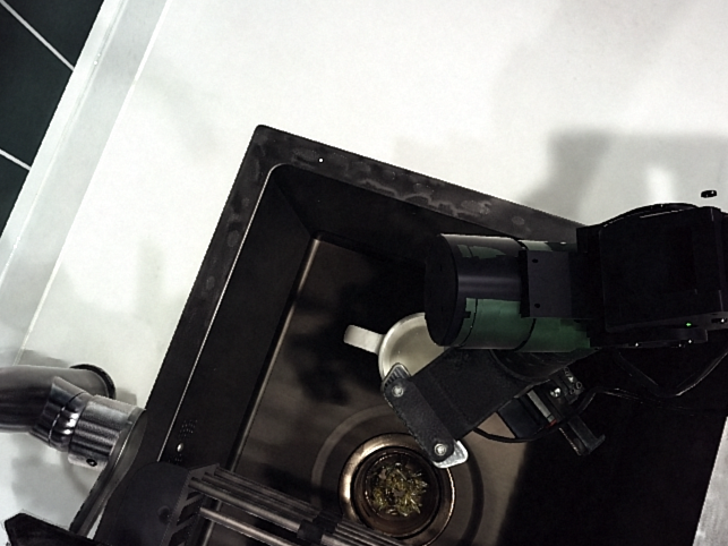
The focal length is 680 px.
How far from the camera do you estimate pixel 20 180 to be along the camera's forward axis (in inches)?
18.04

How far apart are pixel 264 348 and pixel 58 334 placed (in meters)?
0.216

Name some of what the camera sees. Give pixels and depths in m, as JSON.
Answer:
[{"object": "drain basket", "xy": [165, 483], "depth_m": 0.469}]

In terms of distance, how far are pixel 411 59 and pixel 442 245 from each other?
21.2 centimetres

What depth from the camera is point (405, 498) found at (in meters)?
0.693

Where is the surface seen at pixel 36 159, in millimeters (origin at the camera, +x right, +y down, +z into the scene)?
(-228, -79, 465)

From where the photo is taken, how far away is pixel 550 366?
418 mm

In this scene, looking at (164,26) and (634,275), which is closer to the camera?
(634,275)

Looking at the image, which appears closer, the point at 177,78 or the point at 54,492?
the point at 54,492

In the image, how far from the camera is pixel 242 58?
0.528 metres

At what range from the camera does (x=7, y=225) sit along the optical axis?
1.503 ft

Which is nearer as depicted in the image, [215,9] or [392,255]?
[215,9]

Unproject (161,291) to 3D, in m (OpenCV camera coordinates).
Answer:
(-0.151, 0.014, 0.500)

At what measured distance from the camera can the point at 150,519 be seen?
466 millimetres

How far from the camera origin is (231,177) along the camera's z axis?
51.1 cm

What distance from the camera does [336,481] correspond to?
0.677m

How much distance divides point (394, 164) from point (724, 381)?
27.6 cm

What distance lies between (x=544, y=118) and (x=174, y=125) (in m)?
0.281
